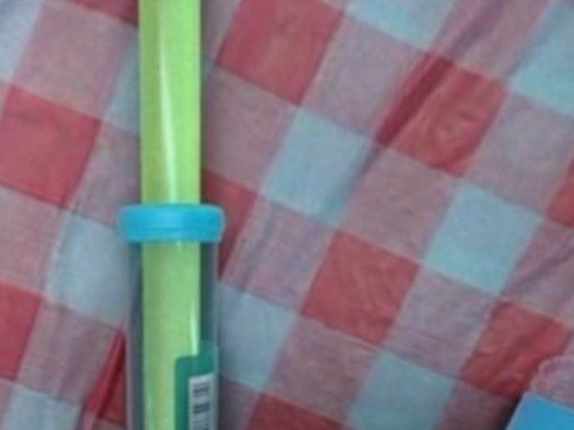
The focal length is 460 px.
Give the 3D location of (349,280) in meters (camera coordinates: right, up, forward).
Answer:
(0.019, -0.024, 0.167)

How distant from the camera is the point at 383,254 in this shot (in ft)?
0.559

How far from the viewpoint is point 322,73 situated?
169 mm

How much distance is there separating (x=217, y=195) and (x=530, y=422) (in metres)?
0.121

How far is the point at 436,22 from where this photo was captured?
180mm

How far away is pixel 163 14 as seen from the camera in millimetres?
133

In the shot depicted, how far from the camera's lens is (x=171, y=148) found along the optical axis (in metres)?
0.131

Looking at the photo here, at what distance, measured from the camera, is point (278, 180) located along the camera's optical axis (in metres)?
0.163

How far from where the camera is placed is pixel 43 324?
0.453ft

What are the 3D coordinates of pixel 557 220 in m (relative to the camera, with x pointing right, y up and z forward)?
(0.087, -0.006, 0.187)

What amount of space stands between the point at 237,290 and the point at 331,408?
55 millimetres

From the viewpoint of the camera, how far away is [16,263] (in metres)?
0.137

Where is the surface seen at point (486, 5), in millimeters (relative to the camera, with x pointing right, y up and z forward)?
(58, 62, 184)

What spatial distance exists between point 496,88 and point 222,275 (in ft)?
0.354

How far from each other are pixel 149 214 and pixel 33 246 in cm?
5.2

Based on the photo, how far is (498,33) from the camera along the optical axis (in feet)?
0.606
